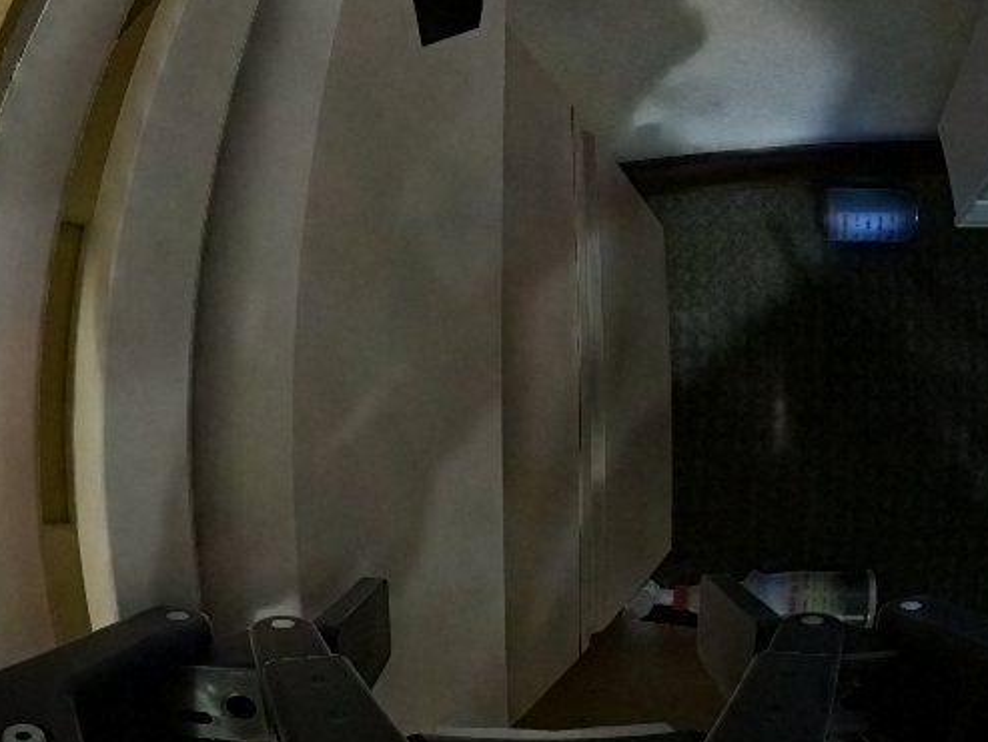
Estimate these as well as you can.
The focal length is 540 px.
Could you tell me how far to the left or right the drawer @ (632,363) is from the fingers (cm)? A rough figure will do. Reply in plain English.
Answer: Looks like 8 centimetres to the right.
Looking down the gripper's axis, how far ahead of the tips is the drawer @ (632,363) (cm)? A rough figure will do. Reply in plain English.
Answer: Close to 32 centimetres.
Tell me the gap between the fingertips and the spot at (103,89). I need it in cm. A rough figure will do. Reply in plain English.
Answer: Close to 35 centimetres.
